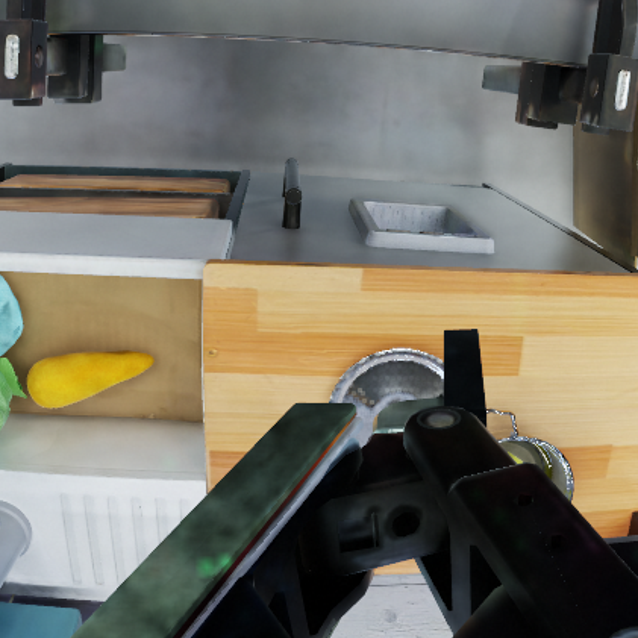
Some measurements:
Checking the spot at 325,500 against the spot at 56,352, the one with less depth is the spot at 325,500.
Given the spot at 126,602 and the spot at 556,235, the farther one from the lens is the spot at 556,235.
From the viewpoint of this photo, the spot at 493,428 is 56.7 centimetres away.
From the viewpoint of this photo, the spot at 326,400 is 55.3 centimetres away.
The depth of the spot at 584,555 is 7.9 centimetres.
